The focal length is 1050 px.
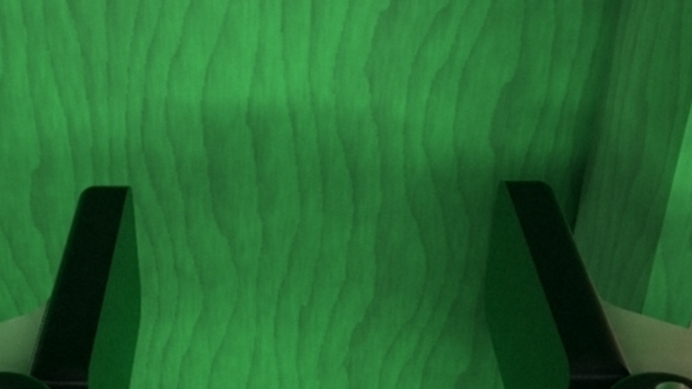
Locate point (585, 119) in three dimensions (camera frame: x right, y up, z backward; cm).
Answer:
(4.0, 1.3, -18.1)

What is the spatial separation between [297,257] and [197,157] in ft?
0.091

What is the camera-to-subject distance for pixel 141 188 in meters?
0.183

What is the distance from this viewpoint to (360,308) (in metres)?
0.200

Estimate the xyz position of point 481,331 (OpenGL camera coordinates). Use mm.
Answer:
(26, -27, -205)

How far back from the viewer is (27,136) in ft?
0.576

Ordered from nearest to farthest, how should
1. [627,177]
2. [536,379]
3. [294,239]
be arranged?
[536,379] → [627,177] → [294,239]

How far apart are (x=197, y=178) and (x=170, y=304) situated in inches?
1.14

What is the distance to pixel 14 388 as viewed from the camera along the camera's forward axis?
0.311 ft

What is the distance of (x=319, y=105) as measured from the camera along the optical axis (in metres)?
0.176

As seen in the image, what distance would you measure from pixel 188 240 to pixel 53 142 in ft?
0.100

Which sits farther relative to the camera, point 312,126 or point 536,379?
point 312,126

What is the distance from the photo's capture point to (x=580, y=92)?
17.8cm

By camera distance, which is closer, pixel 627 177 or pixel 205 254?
pixel 627 177

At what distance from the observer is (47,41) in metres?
0.166

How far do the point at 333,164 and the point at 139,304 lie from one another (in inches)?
2.10

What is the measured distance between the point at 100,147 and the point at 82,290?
0.070 meters

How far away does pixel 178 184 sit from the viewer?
0.600 ft

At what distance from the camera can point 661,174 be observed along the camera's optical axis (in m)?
0.151

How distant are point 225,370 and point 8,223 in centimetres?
5.2

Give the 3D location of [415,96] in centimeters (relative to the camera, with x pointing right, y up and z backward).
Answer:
(1.2, 1.6, -17.6)

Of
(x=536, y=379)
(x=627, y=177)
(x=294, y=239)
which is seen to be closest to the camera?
(x=536, y=379)
